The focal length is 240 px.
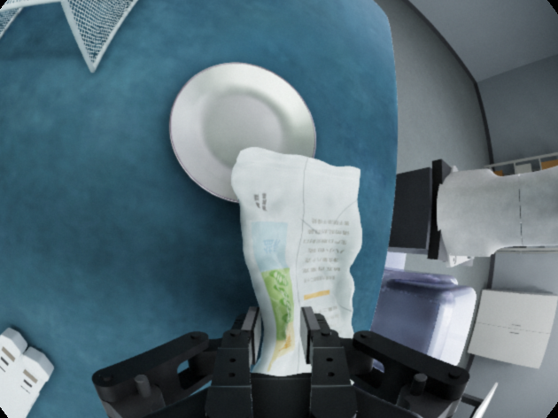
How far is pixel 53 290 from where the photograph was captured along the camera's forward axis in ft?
0.396

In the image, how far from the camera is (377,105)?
0.290 meters

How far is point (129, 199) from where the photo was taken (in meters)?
0.158

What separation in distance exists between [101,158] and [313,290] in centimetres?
20.2

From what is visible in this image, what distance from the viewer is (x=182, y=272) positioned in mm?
172

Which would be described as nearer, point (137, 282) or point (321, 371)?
point (321, 371)

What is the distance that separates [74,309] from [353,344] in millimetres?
205

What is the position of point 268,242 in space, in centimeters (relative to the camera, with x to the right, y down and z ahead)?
(-0.6, 2.1, 14.5)

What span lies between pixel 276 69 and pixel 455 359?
639 mm

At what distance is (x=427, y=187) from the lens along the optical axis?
1.122ft

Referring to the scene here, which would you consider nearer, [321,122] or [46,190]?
[46,190]

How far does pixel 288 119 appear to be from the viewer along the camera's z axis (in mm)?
220

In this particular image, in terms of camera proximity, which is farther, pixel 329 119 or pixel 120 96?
pixel 329 119

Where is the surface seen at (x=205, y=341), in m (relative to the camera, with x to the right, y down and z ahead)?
(-0.033, 0.059, 0.090)

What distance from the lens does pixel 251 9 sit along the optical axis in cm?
21.5

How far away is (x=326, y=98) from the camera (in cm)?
24.8

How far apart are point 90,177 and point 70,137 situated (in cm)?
4.3

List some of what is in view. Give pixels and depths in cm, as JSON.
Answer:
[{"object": "white mesh holder", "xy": [93, 66], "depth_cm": 13.5}]
